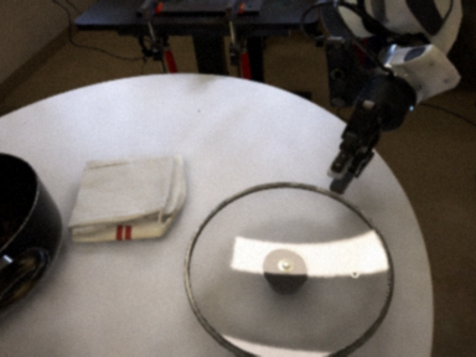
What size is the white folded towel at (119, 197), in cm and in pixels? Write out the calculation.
Real size ≈ 17.2 cm
Endpoints: (75, 200), (185, 194)
Size in the image = √((185 − 75)² + (200 − 194)²) = 110 px
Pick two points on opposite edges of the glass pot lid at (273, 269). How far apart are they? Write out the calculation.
Real size ≈ 24.7 cm
Endpoints: (184, 269), (394, 269)
Size in the image = 394 − 184 = 210 px
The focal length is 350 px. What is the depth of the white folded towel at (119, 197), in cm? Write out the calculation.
Depth = focal length × real size ÷ size in the image = 350 × 17.2 ÷ 110 = 54.7 cm
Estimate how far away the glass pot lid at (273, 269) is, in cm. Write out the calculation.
Depth = focal length × real size ÷ size in the image = 350 × 24.7 ÷ 210 = 41.2 cm
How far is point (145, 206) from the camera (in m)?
0.526
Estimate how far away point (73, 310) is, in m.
0.447
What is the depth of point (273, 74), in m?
2.249
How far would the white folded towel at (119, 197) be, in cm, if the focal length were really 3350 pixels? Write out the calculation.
Depth = focal length × real size ÷ size in the image = 3350 × 17.2 ÷ 110 = 523.8 cm
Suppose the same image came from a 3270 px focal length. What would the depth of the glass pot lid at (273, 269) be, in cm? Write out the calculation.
Depth = focal length × real size ÷ size in the image = 3270 × 24.7 ÷ 210 = 384.6 cm
